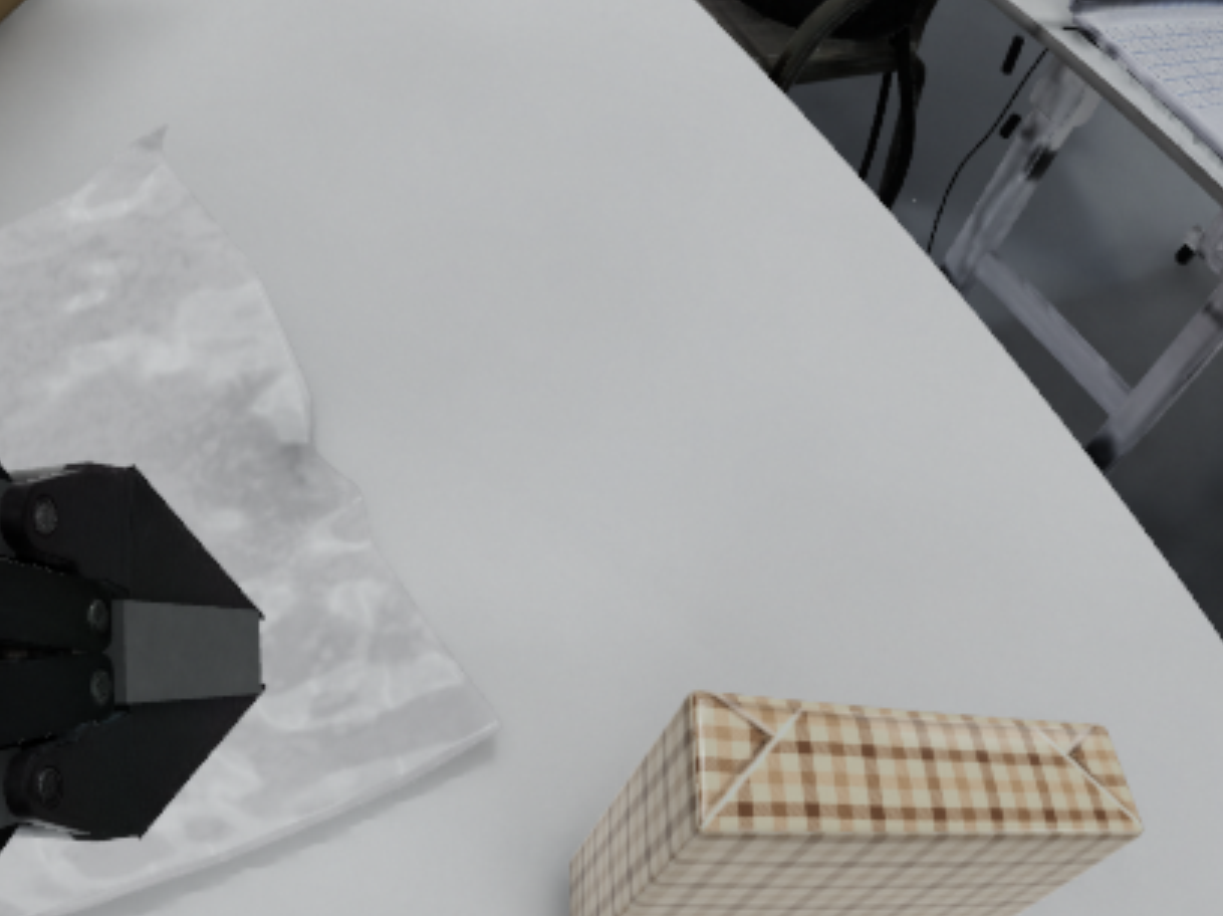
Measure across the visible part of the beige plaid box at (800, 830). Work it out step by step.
Physical size ≈ 12.5 cm
Opposite edges: (591, 830), (1144, 830)
Apparent size = 1144 − 591 = 553 px
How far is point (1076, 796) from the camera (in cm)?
23.6
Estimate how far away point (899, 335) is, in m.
0.451
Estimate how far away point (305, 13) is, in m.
0.461
